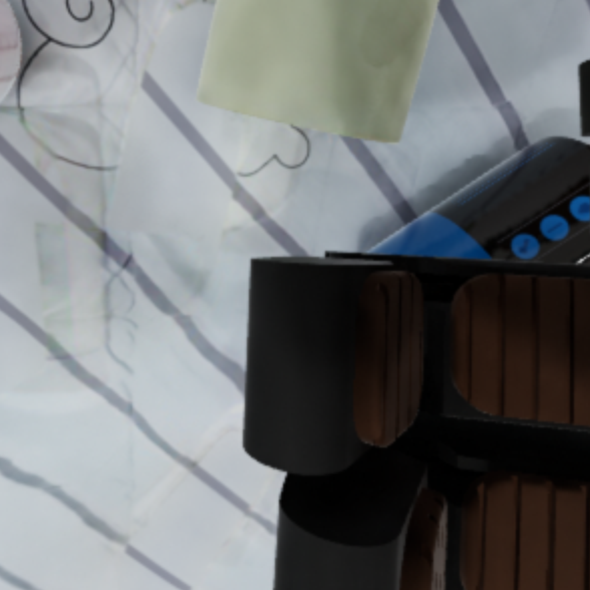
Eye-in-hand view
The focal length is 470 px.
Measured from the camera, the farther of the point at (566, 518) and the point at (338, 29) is the point at (338, 29).
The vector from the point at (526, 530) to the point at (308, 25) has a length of 13 cm.
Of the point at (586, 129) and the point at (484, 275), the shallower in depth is the point at (484, 275).
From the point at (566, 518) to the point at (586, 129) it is 11 cm.
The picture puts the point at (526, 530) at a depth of 7 cm.
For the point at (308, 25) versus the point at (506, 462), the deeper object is the point at (308, 25).
